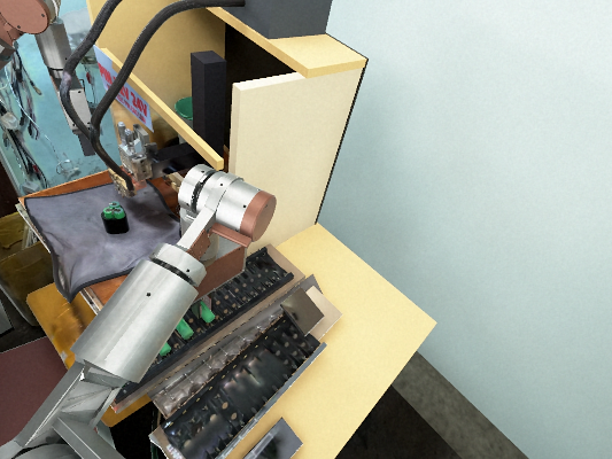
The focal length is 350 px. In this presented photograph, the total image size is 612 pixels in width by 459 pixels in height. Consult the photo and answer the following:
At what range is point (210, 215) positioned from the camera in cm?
41.9

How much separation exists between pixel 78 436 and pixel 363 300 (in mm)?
636

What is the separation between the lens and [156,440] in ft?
1.809

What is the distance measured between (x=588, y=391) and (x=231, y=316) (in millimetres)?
1178

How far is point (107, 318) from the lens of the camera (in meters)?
0.347

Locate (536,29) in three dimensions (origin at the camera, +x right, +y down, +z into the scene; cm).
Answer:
(55.9, -48.4, 81.8)

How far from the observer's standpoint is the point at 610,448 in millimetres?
1103

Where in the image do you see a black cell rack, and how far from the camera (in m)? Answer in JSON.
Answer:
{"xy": [216, 409], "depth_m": 0.595}

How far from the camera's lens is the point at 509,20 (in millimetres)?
851

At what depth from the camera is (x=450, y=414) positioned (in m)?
1.436

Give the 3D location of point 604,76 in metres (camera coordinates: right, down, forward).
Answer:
(0.679, -0.348, 0.761)

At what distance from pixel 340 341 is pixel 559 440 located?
1108mm

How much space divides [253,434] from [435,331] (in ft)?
3.529

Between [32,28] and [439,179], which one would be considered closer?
[32,28]

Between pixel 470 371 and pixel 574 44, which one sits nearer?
pixel 574 44

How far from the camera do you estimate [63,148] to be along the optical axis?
54.47 inches

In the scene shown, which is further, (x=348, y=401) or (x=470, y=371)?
(x=470, y=371)

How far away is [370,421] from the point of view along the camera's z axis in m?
1.361
